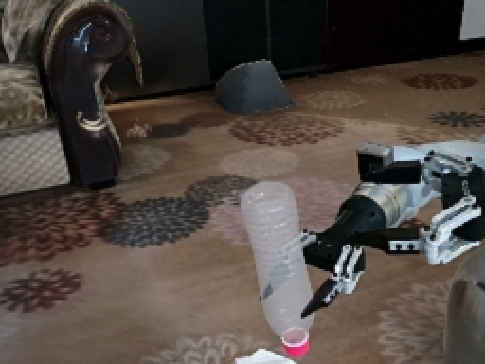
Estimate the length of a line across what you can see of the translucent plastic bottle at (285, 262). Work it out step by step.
Real span ≈ 5.4 cm
Endpoints: (256, 269), (305, 258)
Apparent span = √((305 - 256)² + (269 - 258)²) = 50 px
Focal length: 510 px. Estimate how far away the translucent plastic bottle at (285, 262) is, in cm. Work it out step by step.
Depth = focal length · real span / apparent span = 510 · 5.4 / 50 = 55.1 cm
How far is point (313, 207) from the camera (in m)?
1.786
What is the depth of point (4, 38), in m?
1.810
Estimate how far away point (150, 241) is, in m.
1.630
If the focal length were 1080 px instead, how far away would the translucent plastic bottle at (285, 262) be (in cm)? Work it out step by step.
Depth = focal length · real span / apparent span = 1080 · 5.4 / 50 = 116.6 cm
